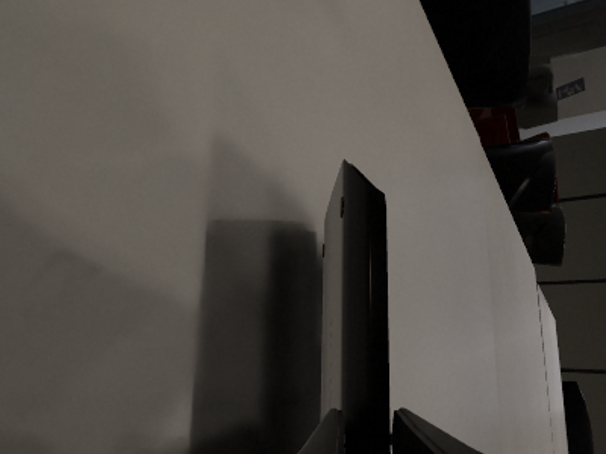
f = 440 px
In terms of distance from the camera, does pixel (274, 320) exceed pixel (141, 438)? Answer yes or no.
Yes
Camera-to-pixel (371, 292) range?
About 10.5 cm
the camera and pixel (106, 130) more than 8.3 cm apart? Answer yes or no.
Yes
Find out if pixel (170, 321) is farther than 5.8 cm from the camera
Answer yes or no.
Yes
